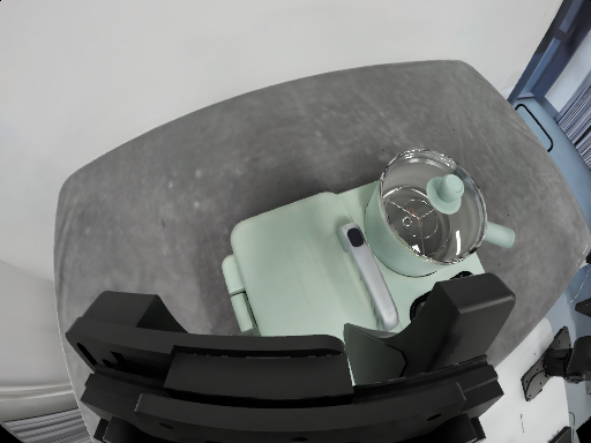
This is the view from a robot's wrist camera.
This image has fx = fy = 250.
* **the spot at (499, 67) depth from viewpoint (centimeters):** 75
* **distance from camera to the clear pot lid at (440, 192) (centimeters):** 25
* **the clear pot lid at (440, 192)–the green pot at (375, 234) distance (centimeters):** 10
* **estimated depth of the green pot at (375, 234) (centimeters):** 32
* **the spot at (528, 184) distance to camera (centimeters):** 46
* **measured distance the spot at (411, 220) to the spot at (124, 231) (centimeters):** 50
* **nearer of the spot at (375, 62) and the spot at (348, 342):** spot at (348, 342)
